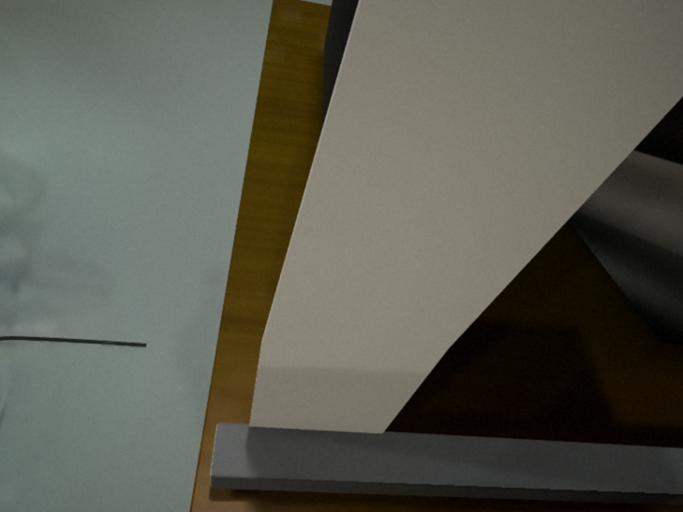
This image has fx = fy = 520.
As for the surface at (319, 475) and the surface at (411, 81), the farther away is the surface at (319, 475).
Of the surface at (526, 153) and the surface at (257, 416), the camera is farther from the surface at (257, 416).
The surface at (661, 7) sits 82 millimetres from the camera.
